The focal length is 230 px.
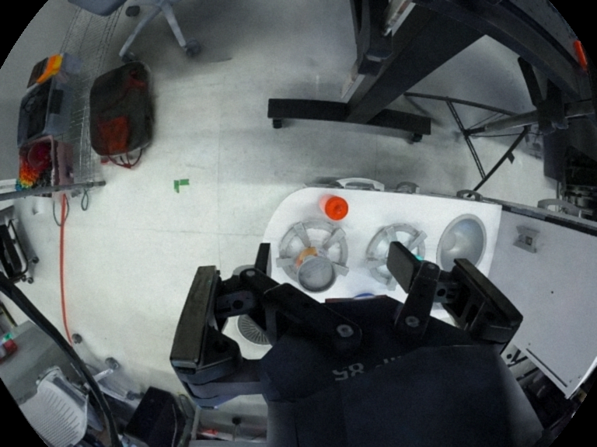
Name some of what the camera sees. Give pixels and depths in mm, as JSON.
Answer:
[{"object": "labelled can", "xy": [315, 251], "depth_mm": 381}, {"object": "backpack", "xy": [120, 107], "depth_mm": 655}, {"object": "office chair", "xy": [190, 43], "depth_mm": 657}]

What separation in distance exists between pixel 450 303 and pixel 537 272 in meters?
0.463

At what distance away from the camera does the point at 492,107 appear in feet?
1.638

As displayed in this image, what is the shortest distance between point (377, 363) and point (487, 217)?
57.2 cm

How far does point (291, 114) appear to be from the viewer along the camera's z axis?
28.17 inches

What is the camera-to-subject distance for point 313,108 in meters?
0.712

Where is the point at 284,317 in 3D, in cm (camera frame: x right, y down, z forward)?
(-0.6, 4.0, 9.4)

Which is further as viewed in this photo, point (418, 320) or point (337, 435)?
point (418, 320)

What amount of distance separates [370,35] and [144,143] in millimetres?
933

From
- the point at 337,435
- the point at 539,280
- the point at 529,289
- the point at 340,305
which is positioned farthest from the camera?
the point at 529,289

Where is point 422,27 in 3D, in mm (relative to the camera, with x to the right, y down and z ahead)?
(153, -242, 183)

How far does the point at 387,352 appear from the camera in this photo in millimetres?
65

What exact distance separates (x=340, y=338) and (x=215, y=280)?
0.206 feet

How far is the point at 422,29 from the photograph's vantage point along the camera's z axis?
18.5cm

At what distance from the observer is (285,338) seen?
0.075 metres

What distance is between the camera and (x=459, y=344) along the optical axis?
2.50 inches

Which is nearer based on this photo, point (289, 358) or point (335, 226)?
point (289, 358)

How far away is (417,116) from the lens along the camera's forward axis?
0.717 metres
